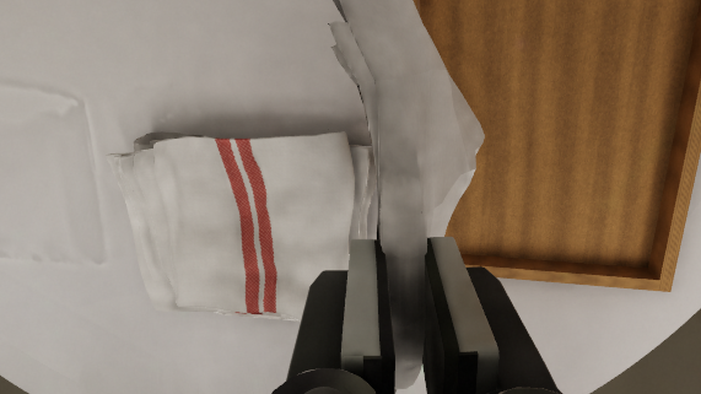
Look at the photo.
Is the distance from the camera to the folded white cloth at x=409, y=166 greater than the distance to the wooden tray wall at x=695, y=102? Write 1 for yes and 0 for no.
0
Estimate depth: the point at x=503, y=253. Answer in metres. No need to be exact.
Looks like 0.30 metres.
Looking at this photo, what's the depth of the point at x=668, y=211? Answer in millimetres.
The depth is 249 millimetres.
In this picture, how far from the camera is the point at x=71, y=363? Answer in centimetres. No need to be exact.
45 centimetres or so.
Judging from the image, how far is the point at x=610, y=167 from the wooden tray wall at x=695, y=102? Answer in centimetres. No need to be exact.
roughly 6 centimetres
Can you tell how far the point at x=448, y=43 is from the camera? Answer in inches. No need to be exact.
Looks like 10 inches.
